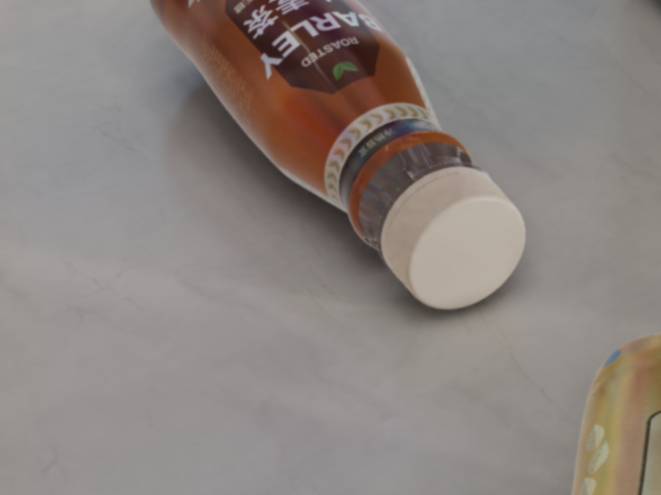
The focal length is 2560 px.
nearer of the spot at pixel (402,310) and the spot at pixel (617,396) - the spot at pixel (617,396)
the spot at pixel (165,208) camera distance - 31.5 in
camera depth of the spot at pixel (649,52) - 34.6 in
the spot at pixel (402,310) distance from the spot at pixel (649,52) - 7.0 in
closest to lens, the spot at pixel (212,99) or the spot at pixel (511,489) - the spot at pixel (511,489)
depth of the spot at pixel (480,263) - 29.1 in
